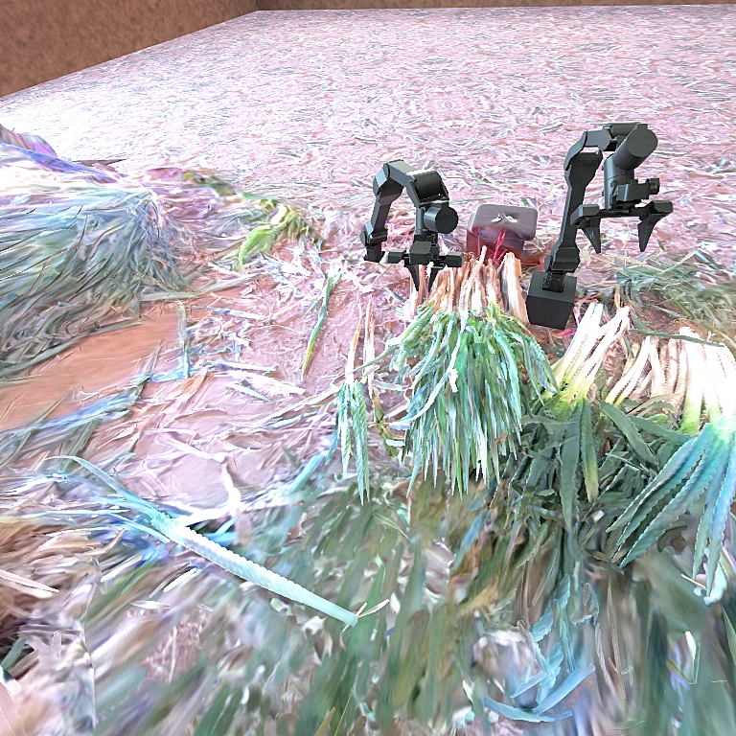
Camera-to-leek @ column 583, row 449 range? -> 99.6 cm
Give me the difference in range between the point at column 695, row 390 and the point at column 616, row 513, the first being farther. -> 19.5 cm
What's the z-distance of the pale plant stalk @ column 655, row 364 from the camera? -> 119.4 cm
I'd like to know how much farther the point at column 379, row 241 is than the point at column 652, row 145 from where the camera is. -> 67.1 cm
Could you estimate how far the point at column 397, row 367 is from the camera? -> 87.1 cm
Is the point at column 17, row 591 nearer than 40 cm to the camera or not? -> no
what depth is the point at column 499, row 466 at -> 102.1 cm
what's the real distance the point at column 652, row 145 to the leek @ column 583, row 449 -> 65.3 cm
